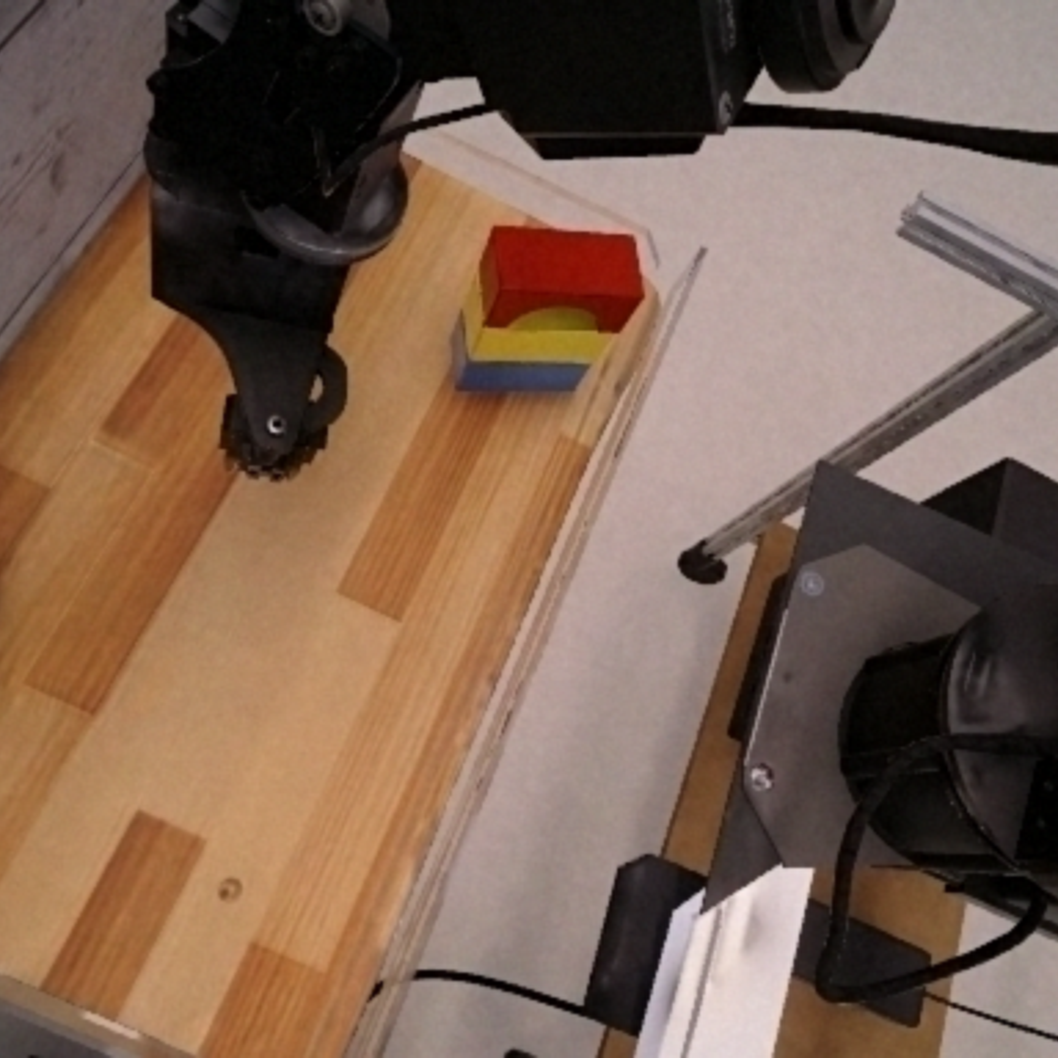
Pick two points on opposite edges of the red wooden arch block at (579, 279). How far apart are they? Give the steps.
Real size ~ 6.5 cm
Edges: (480, 275), (641, 283)
Apparent size = sqrt((641 - 480)**2 + (283 - 275)**2) = 161 px
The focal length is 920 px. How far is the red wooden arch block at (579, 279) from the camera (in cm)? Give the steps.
Depth = focal length * real size / apparent size = 920 * 6.5 / 161 = 37.1 cm
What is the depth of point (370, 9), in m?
0.149
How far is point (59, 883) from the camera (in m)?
0.331
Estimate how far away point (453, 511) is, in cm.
41.3
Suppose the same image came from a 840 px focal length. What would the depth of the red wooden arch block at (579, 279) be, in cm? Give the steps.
Depth = focal length * real size / apparent size = 840 * 6.5 / 161 = 33.9 cm
